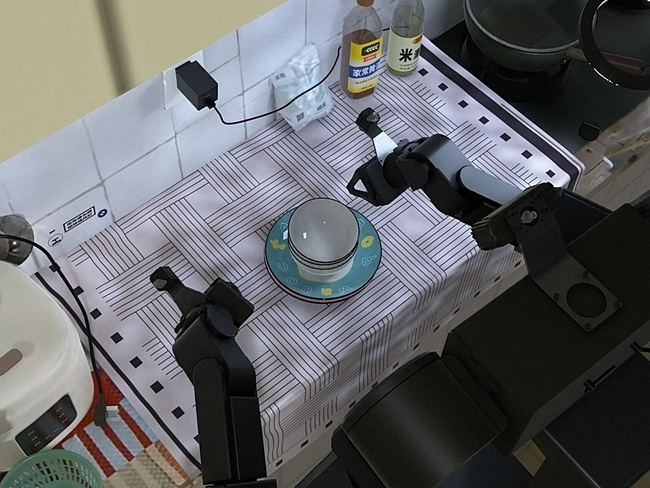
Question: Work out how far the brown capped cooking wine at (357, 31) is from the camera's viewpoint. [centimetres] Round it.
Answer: Looks like 164 centimetres.

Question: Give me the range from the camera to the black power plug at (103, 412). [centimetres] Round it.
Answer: 140 centimetres, roughly.

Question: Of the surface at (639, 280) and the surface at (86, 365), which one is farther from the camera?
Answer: The surface at (86, 365) is further away.

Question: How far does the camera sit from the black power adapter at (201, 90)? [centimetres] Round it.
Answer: Estimated at 141 centimetres.

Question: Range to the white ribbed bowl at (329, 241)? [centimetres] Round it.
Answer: 153 centimetres, roughly.

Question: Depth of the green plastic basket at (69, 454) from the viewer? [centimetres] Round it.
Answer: 130 centimetres.

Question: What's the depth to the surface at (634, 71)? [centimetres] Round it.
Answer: Roughly 169 centimetres from the viewpoint.

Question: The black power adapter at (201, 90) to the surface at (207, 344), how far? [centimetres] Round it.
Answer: roughly 45 centimetres

